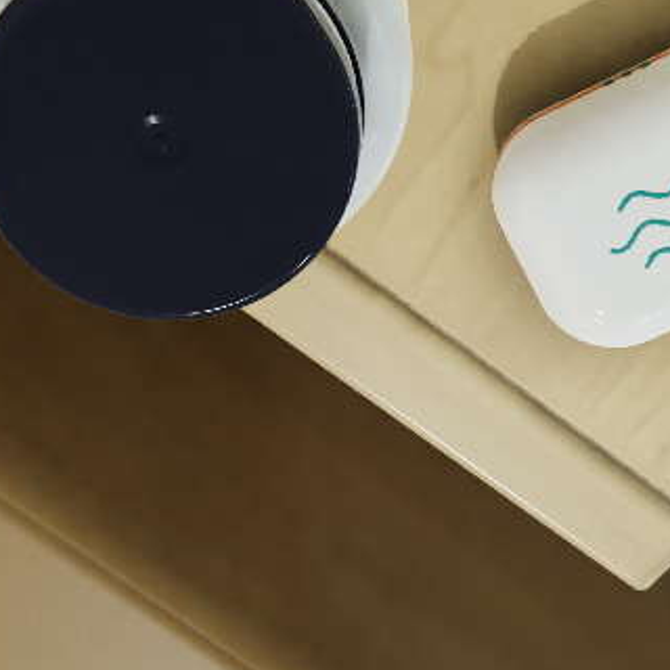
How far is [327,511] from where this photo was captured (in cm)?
40.2

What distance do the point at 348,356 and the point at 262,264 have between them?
0.392 ft

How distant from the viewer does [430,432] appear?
26.6 cm

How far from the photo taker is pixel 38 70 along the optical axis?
0.134m

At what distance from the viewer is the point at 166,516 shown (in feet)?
1.131

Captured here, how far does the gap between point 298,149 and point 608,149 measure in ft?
0.325

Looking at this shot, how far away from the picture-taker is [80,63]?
0.437 ft

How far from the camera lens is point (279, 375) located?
448 mm

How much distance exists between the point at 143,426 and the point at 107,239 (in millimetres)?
232

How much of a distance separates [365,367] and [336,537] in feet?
0.466

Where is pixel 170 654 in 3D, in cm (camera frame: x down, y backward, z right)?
(7.3, -33.4, -3.8)

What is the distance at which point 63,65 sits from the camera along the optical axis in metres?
0.133

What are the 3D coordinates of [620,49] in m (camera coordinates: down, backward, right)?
(-0.049, -0.237, 0.049)

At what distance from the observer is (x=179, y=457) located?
1.212 feet
